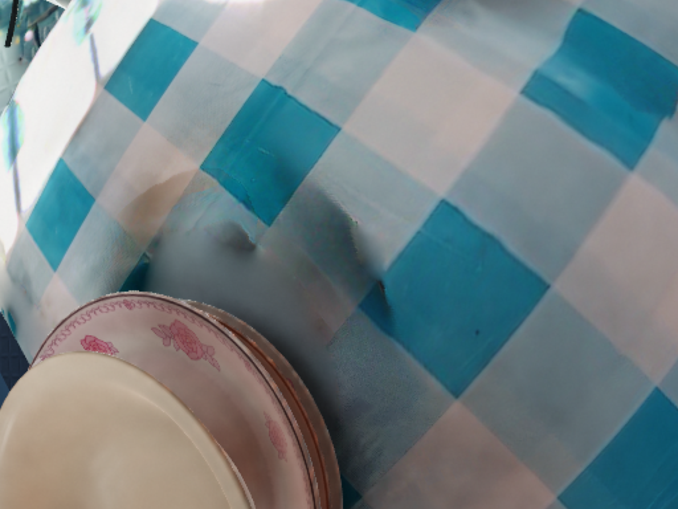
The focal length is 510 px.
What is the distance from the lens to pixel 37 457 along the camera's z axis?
139 millimetres

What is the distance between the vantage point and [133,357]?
216 millimetres

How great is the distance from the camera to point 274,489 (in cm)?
18.4

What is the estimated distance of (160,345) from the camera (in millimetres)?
208

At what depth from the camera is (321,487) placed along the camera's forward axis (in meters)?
0.174

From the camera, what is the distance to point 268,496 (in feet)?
0.610

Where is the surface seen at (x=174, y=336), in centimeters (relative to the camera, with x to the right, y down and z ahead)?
(-6.9, 3.4, 20.0)

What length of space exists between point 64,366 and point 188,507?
61 millimetres

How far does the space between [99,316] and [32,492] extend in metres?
0.087

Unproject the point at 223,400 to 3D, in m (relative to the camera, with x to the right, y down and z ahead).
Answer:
(-0.048, 0.061, 0.201)

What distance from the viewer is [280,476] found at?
0.181 m

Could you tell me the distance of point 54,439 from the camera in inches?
5.56

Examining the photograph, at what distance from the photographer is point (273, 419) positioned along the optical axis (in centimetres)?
17.5

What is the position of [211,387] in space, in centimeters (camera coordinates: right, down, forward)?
(-5.4, 5.6, 20.3)
